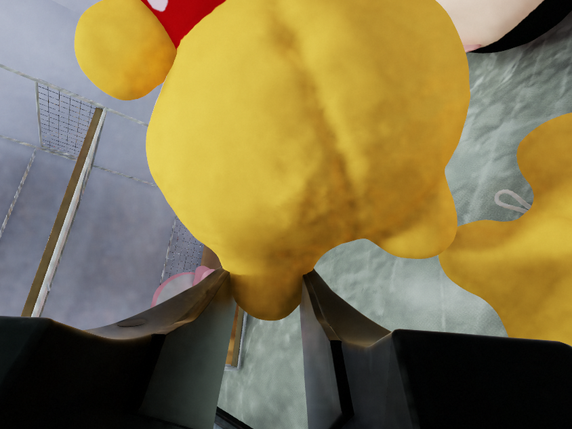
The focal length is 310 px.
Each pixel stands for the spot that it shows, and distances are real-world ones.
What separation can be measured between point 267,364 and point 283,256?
1.008 feet

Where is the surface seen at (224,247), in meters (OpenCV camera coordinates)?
(-0.022, 0.011, 0.109)

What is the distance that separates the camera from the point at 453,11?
0.198 meters

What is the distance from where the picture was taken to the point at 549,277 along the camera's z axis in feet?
0.375

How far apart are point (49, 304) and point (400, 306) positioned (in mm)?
555

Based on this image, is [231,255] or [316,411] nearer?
[316,411]

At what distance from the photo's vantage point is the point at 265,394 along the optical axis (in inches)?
14.11

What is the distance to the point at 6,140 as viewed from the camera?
531 millimetres

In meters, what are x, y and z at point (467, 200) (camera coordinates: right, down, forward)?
(0.133, -0.010, 0.234)

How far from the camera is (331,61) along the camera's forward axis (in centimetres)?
7.5

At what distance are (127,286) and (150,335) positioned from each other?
600mm

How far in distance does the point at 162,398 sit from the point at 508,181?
240 millimetres

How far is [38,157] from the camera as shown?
55.2 cm

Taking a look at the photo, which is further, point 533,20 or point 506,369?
point 533,20

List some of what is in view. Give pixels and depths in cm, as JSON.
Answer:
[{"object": "yellow stuffed toy", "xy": [301, 124], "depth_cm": 7.8}]

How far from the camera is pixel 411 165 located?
87 millimetres

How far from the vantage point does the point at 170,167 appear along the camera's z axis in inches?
3.91
